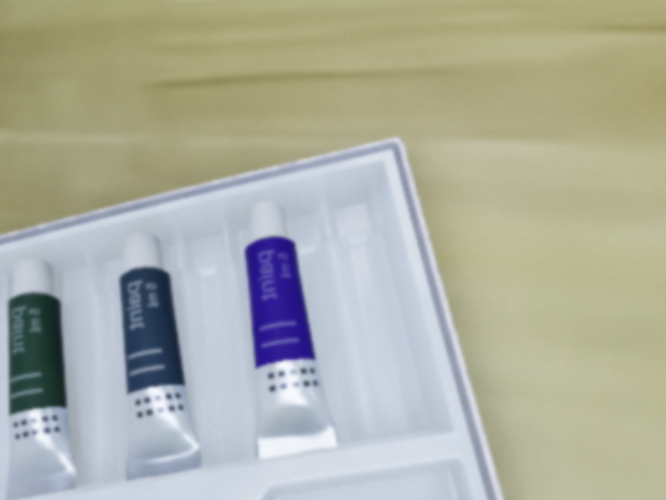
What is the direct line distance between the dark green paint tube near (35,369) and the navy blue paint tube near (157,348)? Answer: 0.034m or so.
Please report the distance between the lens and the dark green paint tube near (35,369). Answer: Around 0.114m.
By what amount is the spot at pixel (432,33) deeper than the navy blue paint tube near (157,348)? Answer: Something like 0.054m.
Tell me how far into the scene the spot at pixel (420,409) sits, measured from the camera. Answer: About 0.113m from the camera.
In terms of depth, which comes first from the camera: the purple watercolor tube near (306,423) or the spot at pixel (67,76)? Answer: The purple watercolor tube near (306,423) is in front.
